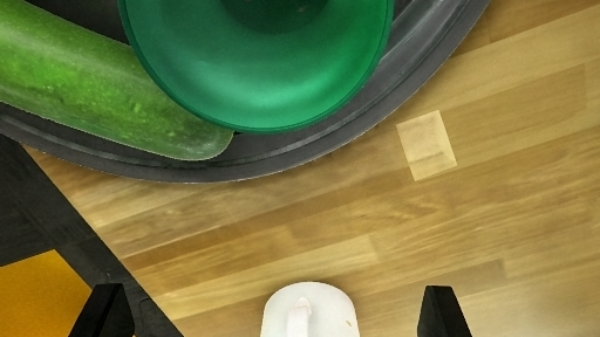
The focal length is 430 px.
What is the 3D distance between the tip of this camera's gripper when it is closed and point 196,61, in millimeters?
78

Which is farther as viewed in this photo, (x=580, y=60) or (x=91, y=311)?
(x=580, y=60)

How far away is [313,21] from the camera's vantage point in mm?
194

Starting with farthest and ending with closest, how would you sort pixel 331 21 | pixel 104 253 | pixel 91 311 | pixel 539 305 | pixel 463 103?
pixel 104 253, pixel 539 305, pixel 463 103, pixel 331 21, pixel 91 311

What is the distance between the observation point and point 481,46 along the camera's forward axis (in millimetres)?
208

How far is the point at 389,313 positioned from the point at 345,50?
8.80 inches

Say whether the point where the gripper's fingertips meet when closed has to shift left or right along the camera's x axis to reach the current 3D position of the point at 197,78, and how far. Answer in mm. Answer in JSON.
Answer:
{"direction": "left", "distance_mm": 28}

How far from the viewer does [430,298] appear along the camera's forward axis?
0.117 m

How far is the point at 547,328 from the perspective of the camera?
0.319 meters

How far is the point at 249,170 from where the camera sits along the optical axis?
0.755 feet

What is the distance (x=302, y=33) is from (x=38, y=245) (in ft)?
4.519

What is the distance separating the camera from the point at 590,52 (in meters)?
0.209

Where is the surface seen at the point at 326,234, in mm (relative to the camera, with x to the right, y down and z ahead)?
(17, 42, 272)

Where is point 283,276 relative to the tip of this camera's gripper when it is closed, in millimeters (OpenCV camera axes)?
(-4, 40, 154)

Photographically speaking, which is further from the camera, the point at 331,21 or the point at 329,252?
the point at 329,252

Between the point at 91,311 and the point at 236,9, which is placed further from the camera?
the point at 236,9

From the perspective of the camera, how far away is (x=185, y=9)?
157 mm

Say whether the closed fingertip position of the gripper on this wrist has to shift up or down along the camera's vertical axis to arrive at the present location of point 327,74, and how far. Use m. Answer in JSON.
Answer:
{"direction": "up", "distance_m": 0.067}

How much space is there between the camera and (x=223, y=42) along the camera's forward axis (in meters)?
0.174

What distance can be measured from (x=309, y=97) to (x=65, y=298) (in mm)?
1550

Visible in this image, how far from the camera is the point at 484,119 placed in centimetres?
22.9

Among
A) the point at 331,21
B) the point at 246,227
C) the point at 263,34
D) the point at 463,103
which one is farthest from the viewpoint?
the point at 246,227

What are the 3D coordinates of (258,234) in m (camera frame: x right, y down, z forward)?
(-0.026, 0.042, 0.272)

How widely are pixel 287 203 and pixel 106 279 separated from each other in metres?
1.301

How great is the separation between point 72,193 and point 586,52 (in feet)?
0.947

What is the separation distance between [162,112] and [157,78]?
0.057 meters

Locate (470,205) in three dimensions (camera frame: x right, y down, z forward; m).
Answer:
(0.103, 0.022, 0.259)
